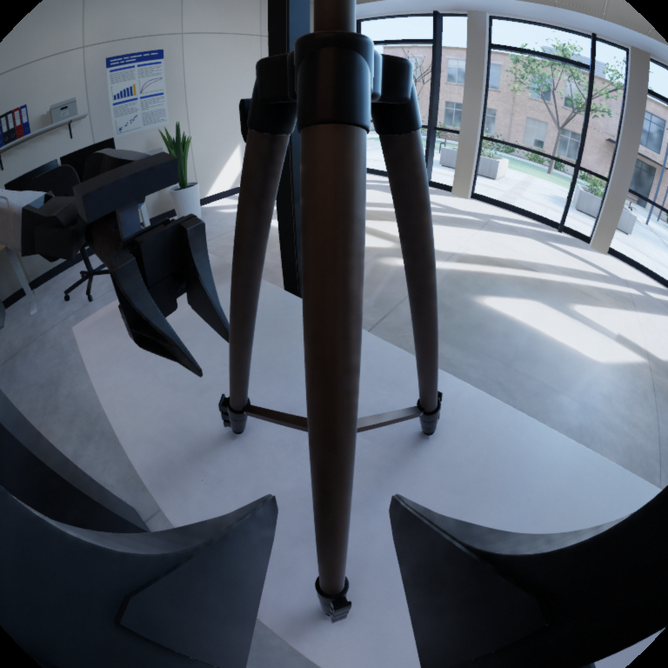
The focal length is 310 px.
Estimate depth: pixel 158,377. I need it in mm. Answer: 436
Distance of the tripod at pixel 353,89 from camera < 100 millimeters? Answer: Yes
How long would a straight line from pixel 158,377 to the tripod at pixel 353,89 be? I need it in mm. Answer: 492
